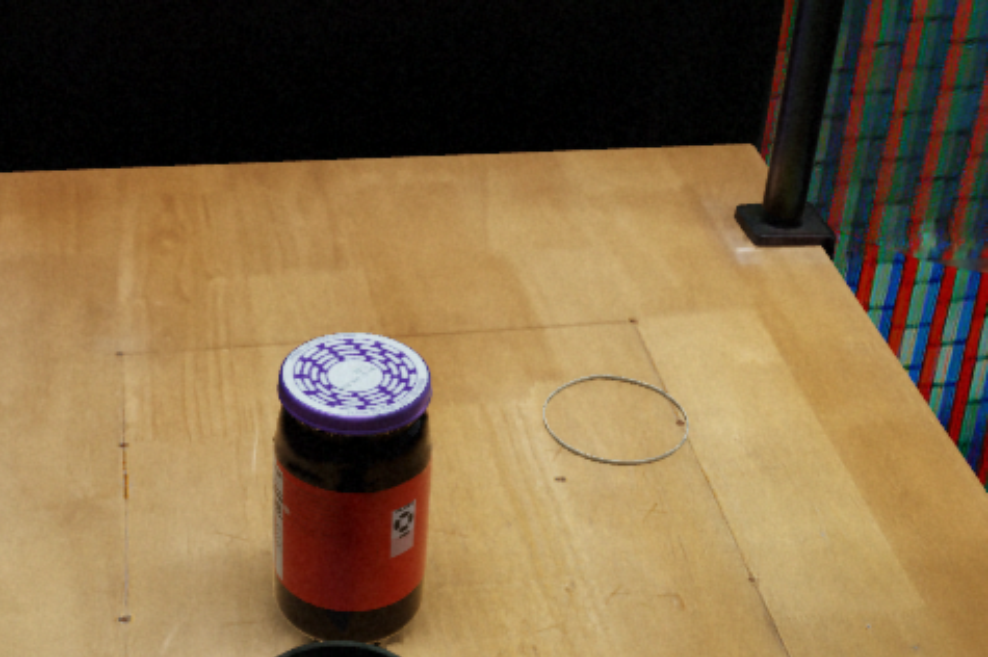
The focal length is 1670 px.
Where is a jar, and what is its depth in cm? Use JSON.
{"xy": [327, 560], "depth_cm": 73.2}
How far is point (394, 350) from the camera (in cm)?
73.1
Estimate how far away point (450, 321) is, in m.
0.993
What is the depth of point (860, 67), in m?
1.438
